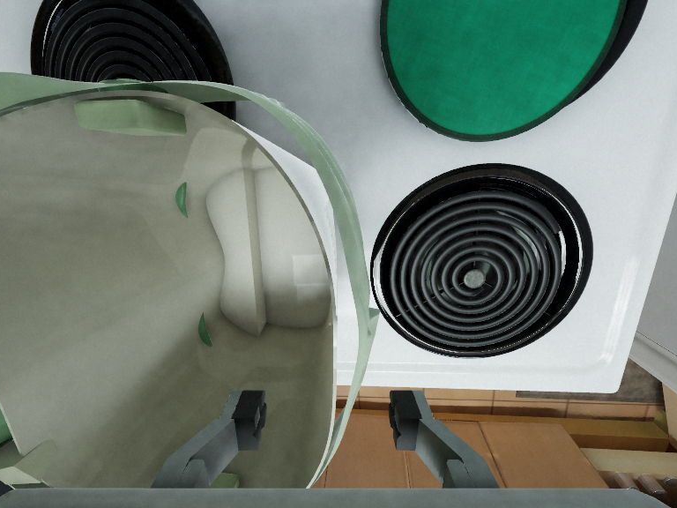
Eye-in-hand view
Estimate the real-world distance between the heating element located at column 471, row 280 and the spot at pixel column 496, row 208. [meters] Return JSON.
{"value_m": 0.085}

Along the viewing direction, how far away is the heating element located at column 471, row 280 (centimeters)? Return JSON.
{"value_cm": 31.8}

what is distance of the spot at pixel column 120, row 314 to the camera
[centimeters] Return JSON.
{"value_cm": 19.9}

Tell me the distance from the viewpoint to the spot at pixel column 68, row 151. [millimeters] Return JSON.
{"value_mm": 141}

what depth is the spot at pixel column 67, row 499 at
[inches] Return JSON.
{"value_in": 2.9}

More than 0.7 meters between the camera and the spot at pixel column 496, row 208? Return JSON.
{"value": false}

